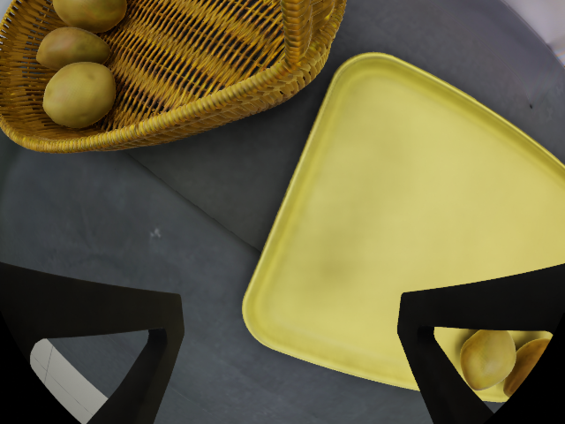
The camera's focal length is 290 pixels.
The left/right displacement of the wicker basket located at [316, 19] relative to the tool tip is 9 mm right.
Measured at the fingertips, my distance to the yellowish oval produce located at [70, 87] is 198 mm.
Straight-line range from the fingertips to the surface at [387, 109]: 152 mm.
The gap between the jaw tips and the surface at [269, 245] is about 98 mm.
In the camera picture, the jaws need to travel toward the surface at [442, 162] by going up.
